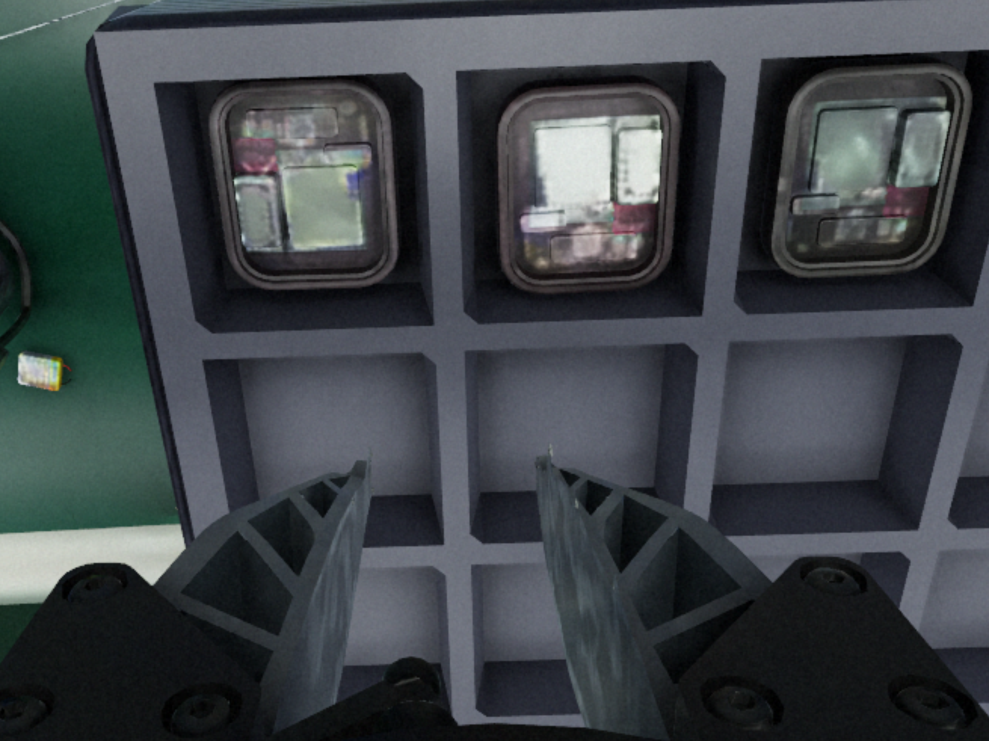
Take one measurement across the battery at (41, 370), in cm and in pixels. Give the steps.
True size ≈ 1.9 cm
Edges: (18, 366), (61, 375)
Size in the image = √((61 − 18)² + (375 − 366)²) = 44 px
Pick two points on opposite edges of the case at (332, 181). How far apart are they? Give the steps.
True size ≈ 3.6 cm
Edges: (217, 187), (398, 178)
Size in the image = √((398 − 217)² + (187 − 178)²) = 181 px
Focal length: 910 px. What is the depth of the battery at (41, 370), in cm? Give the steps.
Depth = focal length × true size ÷ size in the image = 910 × 1.9 ÷ 44 = 39.3 cm
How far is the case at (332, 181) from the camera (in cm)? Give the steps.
Depth = focal length × true size ÷ size in the image = 910 × 3.6 ÷ 181 = 18.1 cm
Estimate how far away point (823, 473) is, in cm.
22.3
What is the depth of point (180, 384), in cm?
19.3
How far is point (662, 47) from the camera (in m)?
0.162
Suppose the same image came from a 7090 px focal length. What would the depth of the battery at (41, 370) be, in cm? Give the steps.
Depth = focal length × true size ÷ size in the image = 7090 × 1.9 ÷ 44 = 306.2 cm
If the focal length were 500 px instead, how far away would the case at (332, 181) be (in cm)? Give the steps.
Depth = focal length × true size ÷ size in the image = 500 × 3.6 ÷ 181 = 9.9 cm
